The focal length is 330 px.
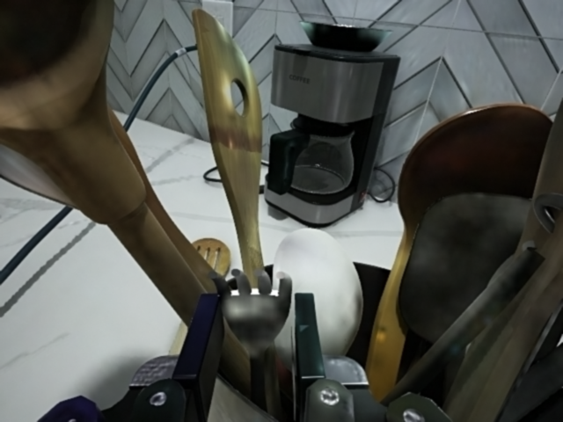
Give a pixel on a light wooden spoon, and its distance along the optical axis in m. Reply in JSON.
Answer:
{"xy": [227, 128], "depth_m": 0.179}

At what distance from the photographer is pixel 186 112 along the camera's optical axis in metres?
0.819

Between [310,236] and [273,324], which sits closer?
[273,324]

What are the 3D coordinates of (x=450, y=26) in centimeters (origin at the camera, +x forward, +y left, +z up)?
(47.7, -24.6, 26.8)

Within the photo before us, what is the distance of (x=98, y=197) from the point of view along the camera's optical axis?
0.106m

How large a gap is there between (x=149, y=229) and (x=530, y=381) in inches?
7.74

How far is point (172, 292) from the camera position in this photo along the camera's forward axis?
142 mm

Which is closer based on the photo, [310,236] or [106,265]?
[310,236]

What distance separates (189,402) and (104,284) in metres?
0.351

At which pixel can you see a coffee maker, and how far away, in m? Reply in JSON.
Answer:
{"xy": [351, 82], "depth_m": 0.410}

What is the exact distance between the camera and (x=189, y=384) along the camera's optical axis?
8.9cm

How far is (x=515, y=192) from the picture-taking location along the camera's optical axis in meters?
0.169

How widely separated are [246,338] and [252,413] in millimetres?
30

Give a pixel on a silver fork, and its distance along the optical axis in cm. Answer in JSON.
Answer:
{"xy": [249, 316], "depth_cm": 12.6}

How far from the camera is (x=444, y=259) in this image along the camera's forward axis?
0.172 meters

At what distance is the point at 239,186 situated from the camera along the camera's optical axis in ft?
0.618

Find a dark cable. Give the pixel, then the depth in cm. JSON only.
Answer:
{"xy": [5, 273], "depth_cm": 32.7}

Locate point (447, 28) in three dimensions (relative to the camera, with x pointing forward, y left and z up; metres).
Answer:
(0.480, -0.242, 0.267)

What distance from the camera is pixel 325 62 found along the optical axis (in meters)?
0.403

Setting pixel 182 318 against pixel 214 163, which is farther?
pixel 214 163

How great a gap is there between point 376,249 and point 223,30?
387 millimetres
